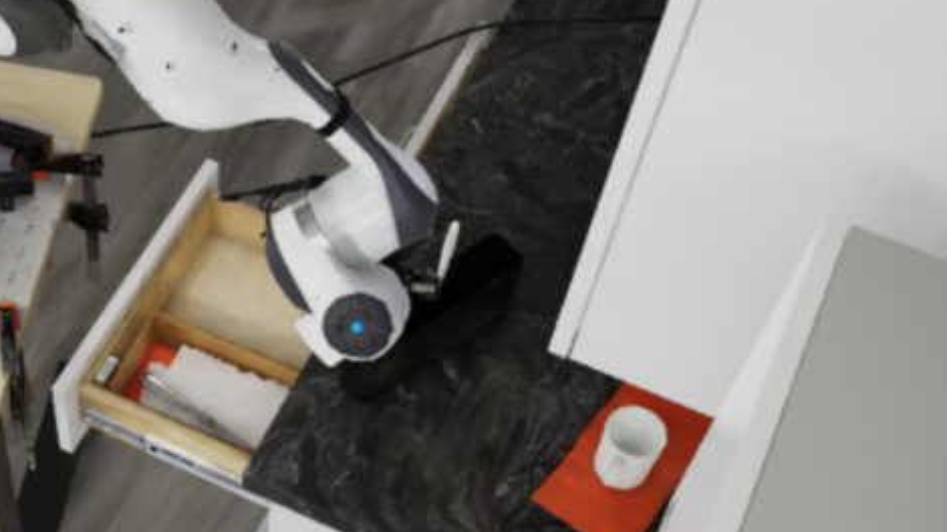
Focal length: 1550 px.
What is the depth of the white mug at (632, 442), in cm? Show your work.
True size ≈ 10.0 cm
Opposite edges: (618, 487), (644, 409)
Size in the image = √((644 − 618)² + (487 − 409)²) = 82 px
Distance = focal length × true size / size in the image = 1550 × 10.0 / 82 = 189.0 cm
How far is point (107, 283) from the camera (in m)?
3.103
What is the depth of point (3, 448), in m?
2.216
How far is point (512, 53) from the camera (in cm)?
229.3
